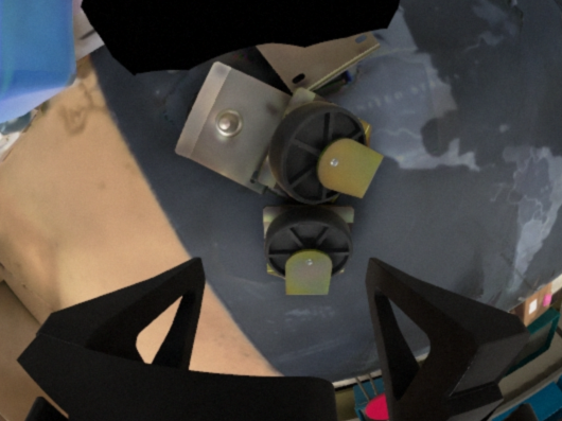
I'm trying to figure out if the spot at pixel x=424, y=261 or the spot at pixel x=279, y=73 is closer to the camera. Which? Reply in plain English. Pretty sure it's the spot at pixel x=279, y=73.
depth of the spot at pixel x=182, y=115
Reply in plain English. Maybe 153 millimetres.
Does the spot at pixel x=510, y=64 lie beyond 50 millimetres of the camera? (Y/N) Y
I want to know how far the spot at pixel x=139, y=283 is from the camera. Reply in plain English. 81 millimetres.
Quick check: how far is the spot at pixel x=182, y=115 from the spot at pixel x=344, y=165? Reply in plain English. Looks like 98 millimetres.
